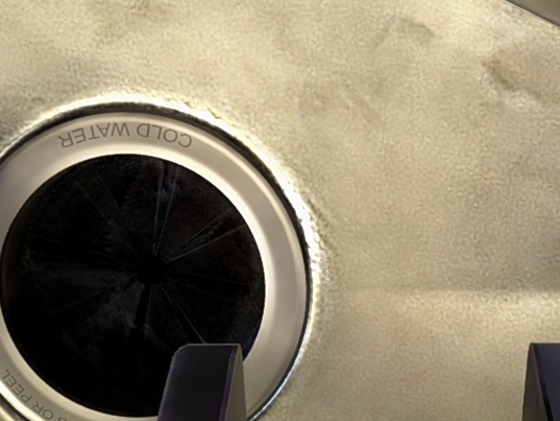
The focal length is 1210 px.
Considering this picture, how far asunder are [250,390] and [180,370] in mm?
286

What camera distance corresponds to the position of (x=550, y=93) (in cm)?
36.8

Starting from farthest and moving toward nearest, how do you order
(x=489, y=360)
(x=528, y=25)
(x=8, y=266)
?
(x=8, y=266) → (x=489, y=360) → (x=528, y=25)

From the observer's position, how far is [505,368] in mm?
389

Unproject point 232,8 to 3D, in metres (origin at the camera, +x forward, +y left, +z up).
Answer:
(0.378, 0.015, 0.062)

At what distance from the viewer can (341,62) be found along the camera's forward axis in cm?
37.7

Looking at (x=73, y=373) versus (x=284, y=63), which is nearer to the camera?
(x=284, y=63)

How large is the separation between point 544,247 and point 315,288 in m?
0.075

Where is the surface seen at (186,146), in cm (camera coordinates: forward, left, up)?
(39.4, 3.0, 2.0)

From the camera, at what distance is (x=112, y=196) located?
431 mm

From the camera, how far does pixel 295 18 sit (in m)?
0.376

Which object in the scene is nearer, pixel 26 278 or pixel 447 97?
pixel 447 97

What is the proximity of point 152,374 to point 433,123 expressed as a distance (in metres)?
0.141

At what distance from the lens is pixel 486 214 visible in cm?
38.1

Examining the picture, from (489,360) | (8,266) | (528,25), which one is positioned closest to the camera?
(528,25)

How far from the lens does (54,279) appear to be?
43.7cm

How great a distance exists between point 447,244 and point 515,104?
0.050 metres

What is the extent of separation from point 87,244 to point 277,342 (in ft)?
0.263

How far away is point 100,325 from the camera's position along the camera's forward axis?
43.5cm

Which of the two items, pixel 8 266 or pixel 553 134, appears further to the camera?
pixel 8 266

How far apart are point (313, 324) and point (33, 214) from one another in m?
0.107

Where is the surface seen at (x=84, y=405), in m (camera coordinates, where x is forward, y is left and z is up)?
(0.412, 0.065, -0.065)

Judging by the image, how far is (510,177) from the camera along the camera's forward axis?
377 millimetres
